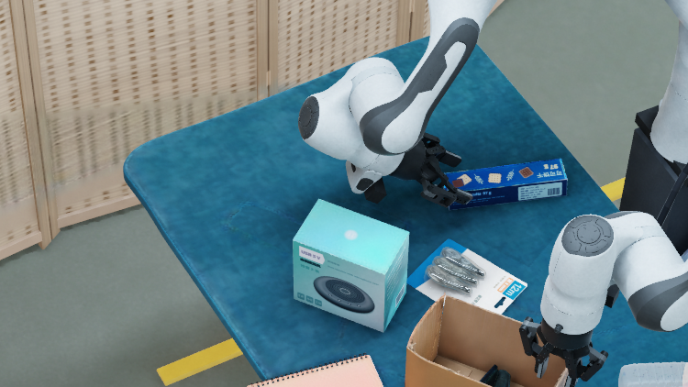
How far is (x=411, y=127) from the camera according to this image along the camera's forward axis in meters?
3.350

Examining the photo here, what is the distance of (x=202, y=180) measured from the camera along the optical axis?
3.679 m

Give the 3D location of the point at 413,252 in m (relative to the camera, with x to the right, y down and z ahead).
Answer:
(0.115, 0.098, 3.588)

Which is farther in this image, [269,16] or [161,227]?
[269,16]

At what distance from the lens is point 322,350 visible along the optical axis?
345.1cm

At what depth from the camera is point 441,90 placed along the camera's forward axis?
10.977ft

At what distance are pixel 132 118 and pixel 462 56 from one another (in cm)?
118.2

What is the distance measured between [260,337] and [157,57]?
0.948 metres

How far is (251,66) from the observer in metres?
4.363

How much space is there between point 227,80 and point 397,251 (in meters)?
1.076

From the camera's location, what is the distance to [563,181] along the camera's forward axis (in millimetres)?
3646

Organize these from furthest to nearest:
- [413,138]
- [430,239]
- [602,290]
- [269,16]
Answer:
[269,16] → [430,239] → [413,138] → [602,290]

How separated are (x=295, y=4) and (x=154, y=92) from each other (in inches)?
13.08

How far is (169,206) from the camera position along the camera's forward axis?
11.938 feet

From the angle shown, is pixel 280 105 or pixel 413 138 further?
pixel 280 105

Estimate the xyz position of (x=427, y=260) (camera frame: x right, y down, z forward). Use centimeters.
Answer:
(13.9, 11.2, 357.2)

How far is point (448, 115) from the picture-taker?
12.449 feet
